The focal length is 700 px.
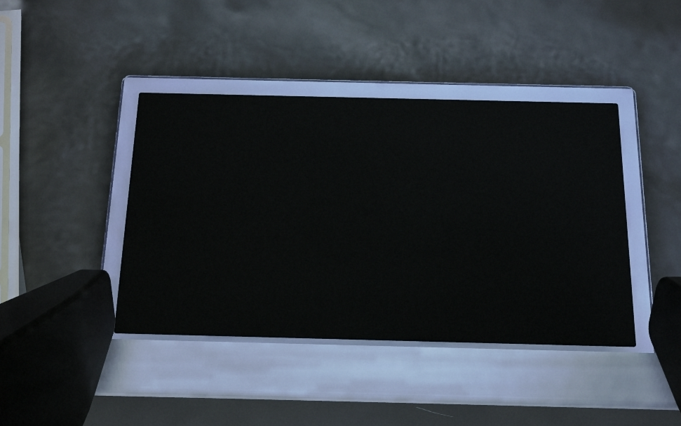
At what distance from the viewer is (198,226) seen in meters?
0.246

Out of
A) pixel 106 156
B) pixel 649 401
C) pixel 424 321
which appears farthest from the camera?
pixel 106 156

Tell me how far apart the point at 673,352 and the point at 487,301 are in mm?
138

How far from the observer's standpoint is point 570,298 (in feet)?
0.787

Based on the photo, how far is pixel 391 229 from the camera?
0.246 meters

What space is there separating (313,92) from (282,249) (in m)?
0.060

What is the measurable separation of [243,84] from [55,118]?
2.87 inches

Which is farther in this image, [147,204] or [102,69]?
[102,69]

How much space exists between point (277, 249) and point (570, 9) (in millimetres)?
150

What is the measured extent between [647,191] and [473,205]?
0.068 metres

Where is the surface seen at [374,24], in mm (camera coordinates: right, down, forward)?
(13, -74, 275)

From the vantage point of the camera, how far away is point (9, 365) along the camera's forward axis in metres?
0.079

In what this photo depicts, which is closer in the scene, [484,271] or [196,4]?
[484,271]

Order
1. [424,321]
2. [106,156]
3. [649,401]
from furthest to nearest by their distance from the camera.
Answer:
[106,156], [424,321], [649,401]

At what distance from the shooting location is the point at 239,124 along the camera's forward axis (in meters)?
0.255

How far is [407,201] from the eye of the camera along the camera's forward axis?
248mm

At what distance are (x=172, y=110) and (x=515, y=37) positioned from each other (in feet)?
0.443

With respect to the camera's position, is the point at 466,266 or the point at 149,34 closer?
the point at 466,266

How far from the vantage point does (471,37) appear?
27.3cm

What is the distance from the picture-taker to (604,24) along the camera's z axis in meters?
0.275

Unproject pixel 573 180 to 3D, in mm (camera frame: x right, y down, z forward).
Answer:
(83, -12, 250)

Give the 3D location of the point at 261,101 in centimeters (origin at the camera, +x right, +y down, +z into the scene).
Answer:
(-2.9, -4.1, 25.7)

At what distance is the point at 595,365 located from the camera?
0.387 feet
